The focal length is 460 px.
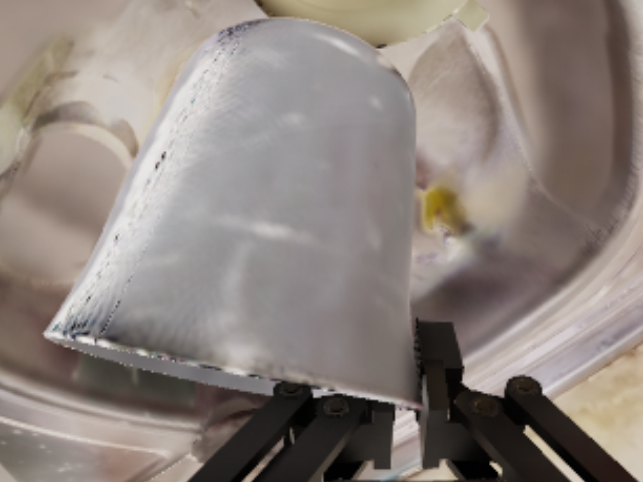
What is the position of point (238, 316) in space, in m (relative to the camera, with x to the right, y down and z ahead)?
(-0.012, 0.011, 0.067)

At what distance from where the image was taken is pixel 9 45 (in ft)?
0.612

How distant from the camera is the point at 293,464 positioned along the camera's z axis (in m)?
0.068

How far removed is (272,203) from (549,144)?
0.275m

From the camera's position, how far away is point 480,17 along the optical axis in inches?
6.13

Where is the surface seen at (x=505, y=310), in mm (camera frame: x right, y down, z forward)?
(137, 51, 321)

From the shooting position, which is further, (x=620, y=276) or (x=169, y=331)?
(x=620, y=276)

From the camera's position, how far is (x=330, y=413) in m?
0.077

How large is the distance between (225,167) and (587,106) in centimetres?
23.2

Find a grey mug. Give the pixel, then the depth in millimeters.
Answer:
(244, 211), 77 millimeters

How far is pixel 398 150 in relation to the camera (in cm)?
10.1

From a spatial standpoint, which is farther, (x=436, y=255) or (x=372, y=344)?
(x=436, y=255)

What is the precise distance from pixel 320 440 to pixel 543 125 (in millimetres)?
283

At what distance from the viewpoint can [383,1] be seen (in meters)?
0.165

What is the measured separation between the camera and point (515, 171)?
320mm

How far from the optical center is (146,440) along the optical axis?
288mm

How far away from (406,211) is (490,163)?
25.1 centimetres

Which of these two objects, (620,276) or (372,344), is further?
(620,276)
